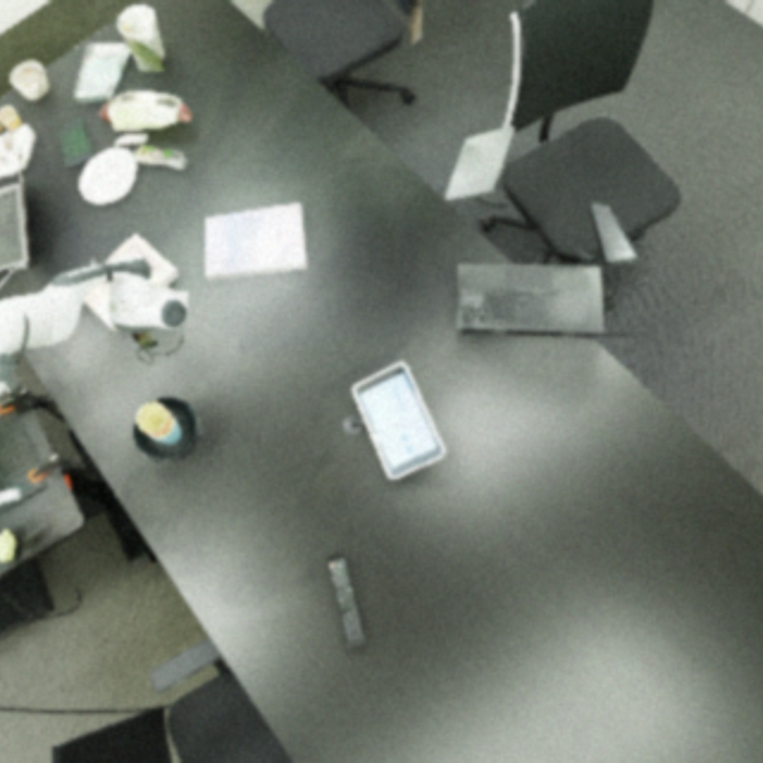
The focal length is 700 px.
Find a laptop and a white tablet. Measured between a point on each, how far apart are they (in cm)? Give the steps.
Laptop: pixel (573, 306), depth ≈ 183.8 cm
White tablet: pixel (387, 392), depth ≈ 177.6 cm
Offset across the image ≈ 54.7 cm
Depth offset = 183.8 - 177.6 = 6.2 cm
Straight-line distance = √(offset across the image² + depth offset²) = √(54.7² + 6.2²) = 55.1 cm
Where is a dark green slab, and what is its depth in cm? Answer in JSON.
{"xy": [70, 137], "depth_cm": 226.5}
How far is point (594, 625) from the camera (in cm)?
158.7
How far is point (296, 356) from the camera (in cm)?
190.9
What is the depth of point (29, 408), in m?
1.935
